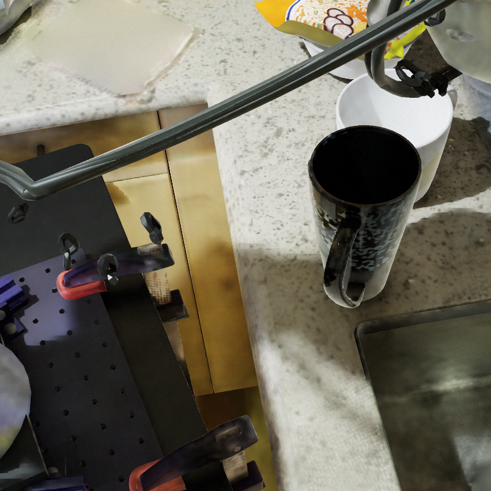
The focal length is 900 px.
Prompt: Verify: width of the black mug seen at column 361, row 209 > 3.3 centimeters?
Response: Yep

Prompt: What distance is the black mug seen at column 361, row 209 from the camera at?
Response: 68.4 centimeters

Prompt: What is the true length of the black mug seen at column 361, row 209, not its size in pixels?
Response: 14.3 centimeters

